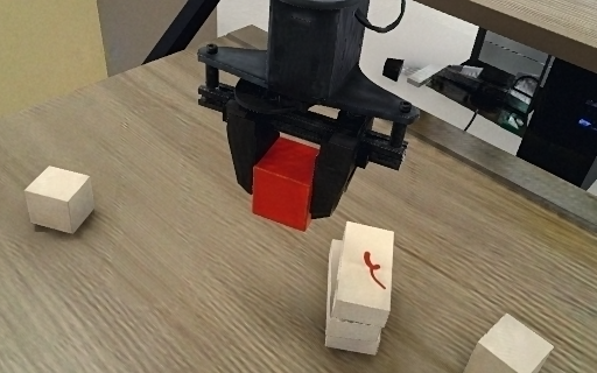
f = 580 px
Which is closer: the spot at x=337, y=161, the off-white block at x=54, y=192?
=> The spot at x=337, y=161
The red cube at x=274, y=191 — depth?
=> 27.6 centimetres
Along the viewing direction, how far away is the spot at x=54, y=202?
=> 36.5 centimetres
Checking: how far is the spot at x=99, y=124 from my camera right now?
=> 47.9 centimetres
Tell me whether the spot at x=68, y=94 is closer to the camera than the spot at x=341, y=215.
=> No
Estimate the distance from the camera to the spot at x=119, y=357.
=> 31.6 centimetres
What's the camera depth reading for the spot at x=254, y=156?
=> 27.0 centimetres
How far is the red cube at x=274, y=191 from the spot at x=337, y=161?
=> 4.1 centimetres
